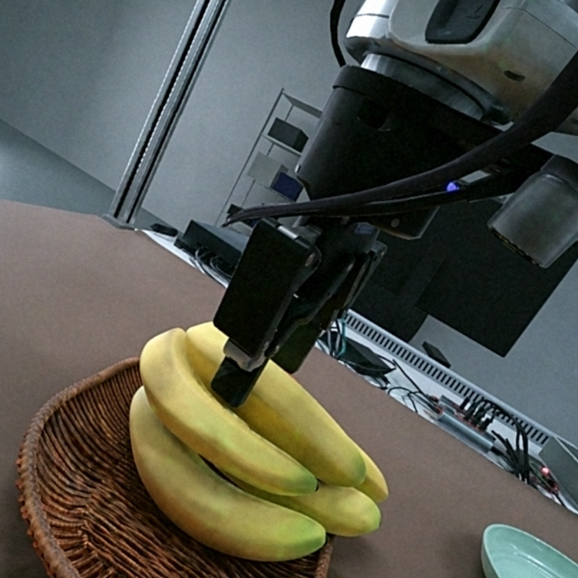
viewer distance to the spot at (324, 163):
213 mm
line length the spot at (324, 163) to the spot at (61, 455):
220 mm
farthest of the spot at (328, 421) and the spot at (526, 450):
the spot at (526, 450)
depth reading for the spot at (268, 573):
263 mm
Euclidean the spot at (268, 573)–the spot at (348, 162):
239 mm
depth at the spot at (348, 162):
206 mm
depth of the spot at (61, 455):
251 mm
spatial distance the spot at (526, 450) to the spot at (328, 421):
642 mm
